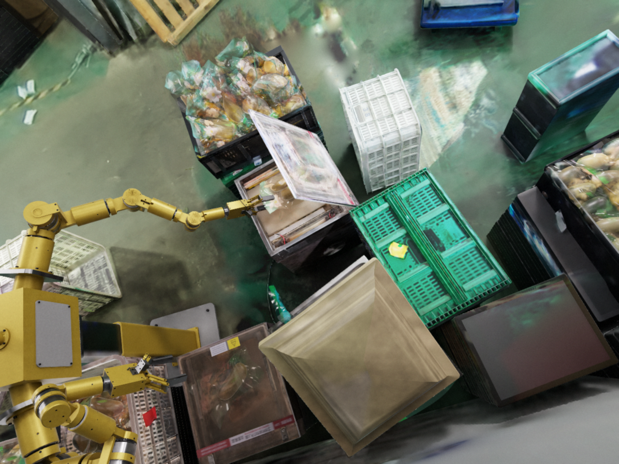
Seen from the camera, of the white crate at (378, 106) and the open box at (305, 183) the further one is the white crate.
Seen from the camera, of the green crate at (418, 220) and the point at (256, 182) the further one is the point at (256, 182).
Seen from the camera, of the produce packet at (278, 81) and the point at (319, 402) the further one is the produce packet at (278, 81).
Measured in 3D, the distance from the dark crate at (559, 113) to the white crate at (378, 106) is 0.86 meters.
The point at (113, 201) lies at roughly 1.71 meters from the camera.
